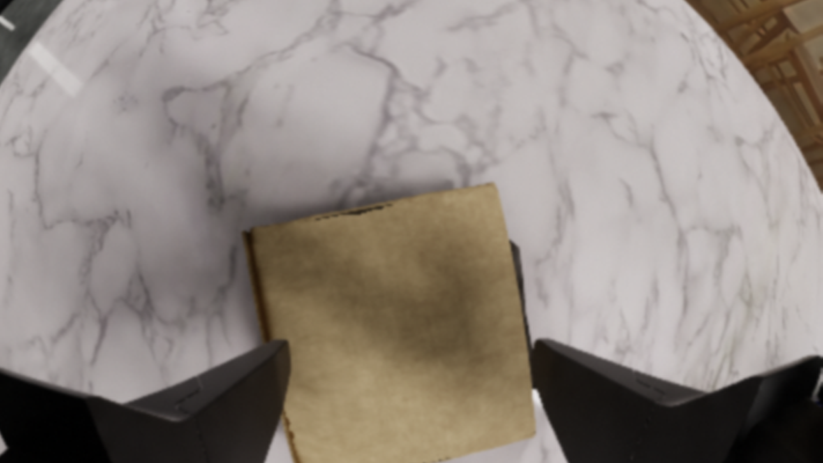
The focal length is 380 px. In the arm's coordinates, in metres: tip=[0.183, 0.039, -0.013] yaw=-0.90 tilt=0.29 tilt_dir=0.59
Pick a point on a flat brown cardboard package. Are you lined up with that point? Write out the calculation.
Flat brown cardboard package: pixel (370, 314)
Going straight down, the gripper lands at: (402, 338)
Gap right in the picture ≈ -0.013 m
Gap up in the picture ≈ 0.009 m
Picture right, in the arm's axes = (cos(yaw), sin(yaw)) = (cos(-0.90), sin(-0.90)) = (0.622, -0.783)
Picture up, in the arm's axes = (-sin(yaw), cos(yaw)) = (0.783, 0.622)
Move = gap right × picture right + gap up × picture up = -0.013 × (0.622, -0.783) + 0.009 × (0.783, 0.622) = (-0.001, 0.016) m
New position = tip + move = (0.183, 0.039) + (-0.001, 0.016) = (0.182, 0.055) m
Distance to move = √((-0.001)² + 0.016²) = 0.016 m
Lined up (within 0.02 m)? 0.016 < 0.02, so yes
